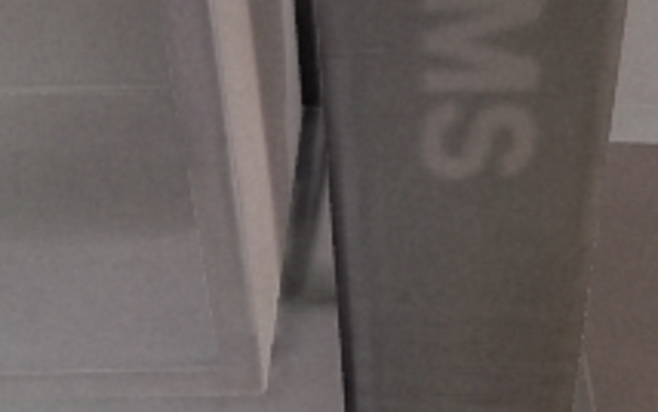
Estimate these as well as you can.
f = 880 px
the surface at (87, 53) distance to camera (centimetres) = 50.5
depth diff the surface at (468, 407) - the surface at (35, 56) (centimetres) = -35.9
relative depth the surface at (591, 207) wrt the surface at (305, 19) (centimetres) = -36.2
